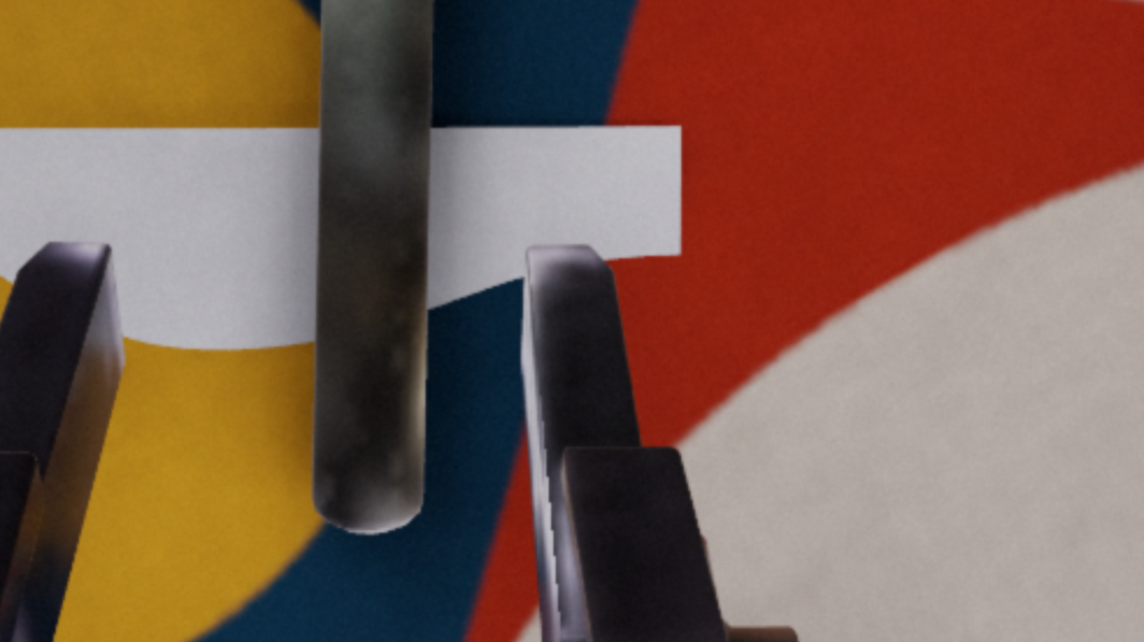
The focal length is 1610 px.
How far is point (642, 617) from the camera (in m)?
0.127
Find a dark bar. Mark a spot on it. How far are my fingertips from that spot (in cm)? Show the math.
Where the fingertips would meet: pixel (327, 307), depth ≈ 18.0 cm
Dark bar: pixel (368, 436), depth ≈ 21.6 cm
Ahead = object depth − fingertip depth = 21.6 − 18.0 = 3.6 cm
Right of the fingertips ≈ 0.3 cm
Down from the fingertips ≈ 2.0 cm
Total distance = √(ahead² + right² + down²) = √(3.6² + 0.3² + 2.0²) = 4.1 cm
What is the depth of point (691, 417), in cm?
23.5
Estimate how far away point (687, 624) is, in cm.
12.6
